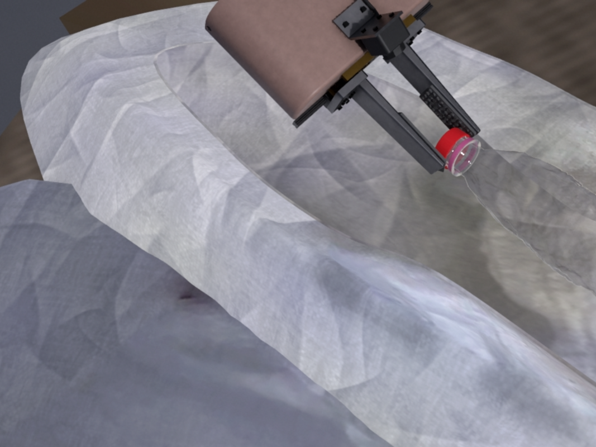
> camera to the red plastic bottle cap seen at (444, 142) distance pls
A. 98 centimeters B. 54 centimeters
B
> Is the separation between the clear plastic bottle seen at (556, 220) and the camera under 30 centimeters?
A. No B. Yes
A
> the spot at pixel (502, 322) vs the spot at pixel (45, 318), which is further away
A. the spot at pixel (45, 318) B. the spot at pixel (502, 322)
A
